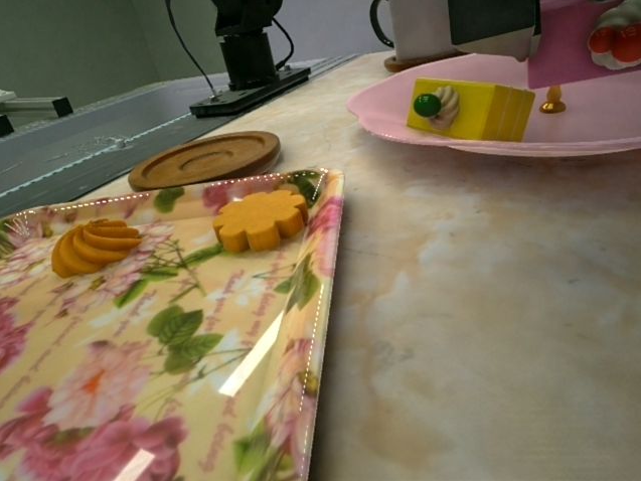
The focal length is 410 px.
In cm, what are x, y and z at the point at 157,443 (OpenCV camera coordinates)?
(-4.2, 5.2, 10.4)

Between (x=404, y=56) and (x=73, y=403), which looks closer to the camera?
(x=73, y=403)

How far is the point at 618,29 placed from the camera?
142 millimetres

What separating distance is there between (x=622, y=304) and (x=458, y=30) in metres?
0.091

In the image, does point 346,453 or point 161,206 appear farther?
point 161,206

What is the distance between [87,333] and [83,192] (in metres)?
0.213

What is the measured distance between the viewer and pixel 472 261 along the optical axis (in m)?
0.151

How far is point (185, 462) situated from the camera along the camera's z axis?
0.098 meters

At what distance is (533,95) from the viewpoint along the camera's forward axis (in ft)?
0.694

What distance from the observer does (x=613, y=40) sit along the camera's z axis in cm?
14.2

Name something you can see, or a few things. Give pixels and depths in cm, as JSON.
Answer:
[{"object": "yellow cake block", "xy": [506, 118], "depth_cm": 20.9}, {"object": "flower-shaped toy food", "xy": [284, 213], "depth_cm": 18.4}]

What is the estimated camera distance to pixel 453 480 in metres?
0.087

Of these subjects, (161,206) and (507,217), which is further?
(161,206)

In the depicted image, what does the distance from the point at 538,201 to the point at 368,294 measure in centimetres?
9.2

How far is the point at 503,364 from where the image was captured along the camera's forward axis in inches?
4.30

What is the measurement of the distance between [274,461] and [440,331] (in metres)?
0.063

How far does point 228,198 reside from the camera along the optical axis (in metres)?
0.224

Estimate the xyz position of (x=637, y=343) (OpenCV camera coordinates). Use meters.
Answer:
(0.083, 0.027, 0.107)
